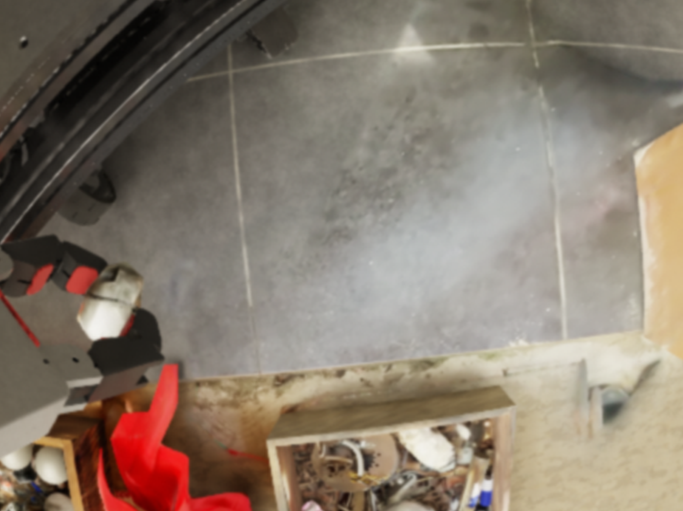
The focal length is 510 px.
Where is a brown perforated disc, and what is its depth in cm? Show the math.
Position in the image: (383, 457)
Edges: (314, 469), (399, 458)
Apparent size = sqrt((399 - 314)^2 + (469 - 458)^2) = 86 px
Physical size: about 11.9 cm
Distance from the camera = focal length * physical size / apparent size = 510 * 11.9 / 86 = 70.6 cm
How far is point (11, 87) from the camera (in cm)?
25.5
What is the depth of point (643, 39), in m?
0.64
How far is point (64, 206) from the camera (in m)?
0.53
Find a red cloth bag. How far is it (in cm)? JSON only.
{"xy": [171, 499], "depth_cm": 64.5}
